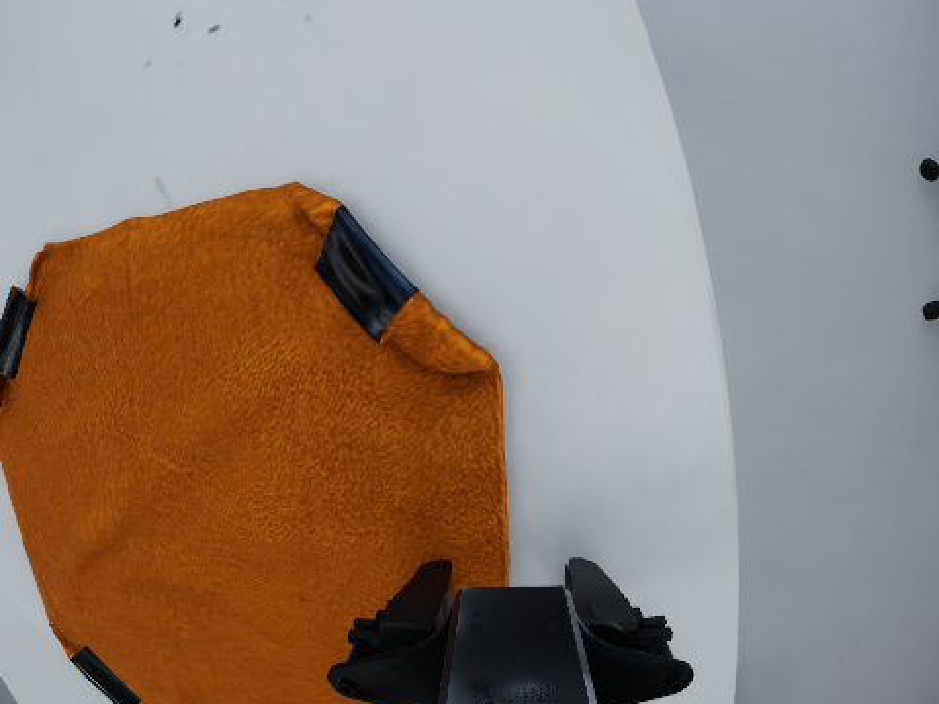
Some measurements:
Input: How far are you from pixel (x=110, y=235)? Measure from the fingertips.
Output: Approximately 22.5 centimeters.
Input: Please state the horizontal and vertical adjustment that aligns the gripper's axis with pixel (x=491, y=0).
Output: Left: 0.6 centimeters and up: 22.9 centimeters.
Input: fingertips to pixel (x=491, y=0), forward component along the approach axis only?
Output: Approximately 1.3 centimeters.
